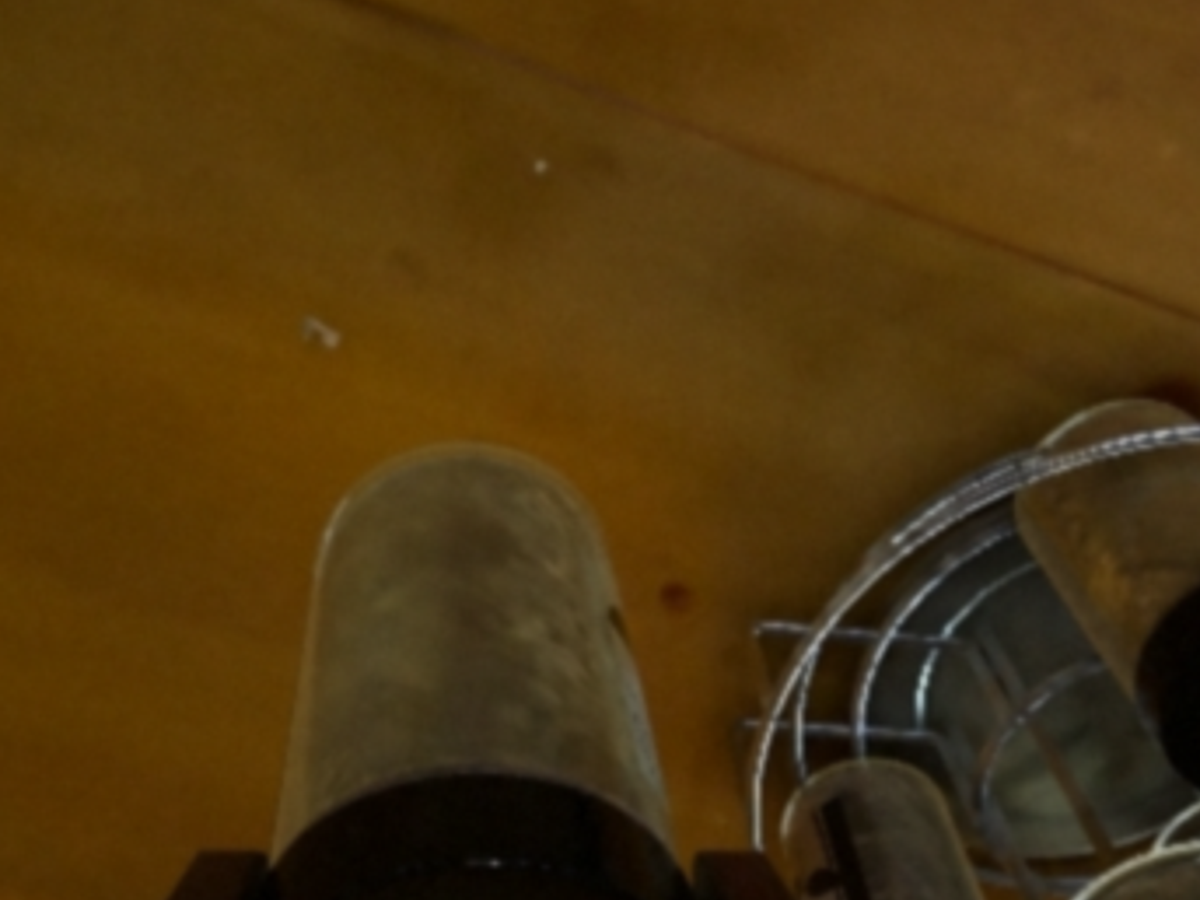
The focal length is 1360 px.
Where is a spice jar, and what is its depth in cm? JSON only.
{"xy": [481, 611], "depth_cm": 14.8}
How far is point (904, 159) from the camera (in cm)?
29.0
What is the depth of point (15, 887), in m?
0.406
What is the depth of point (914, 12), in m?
0.276
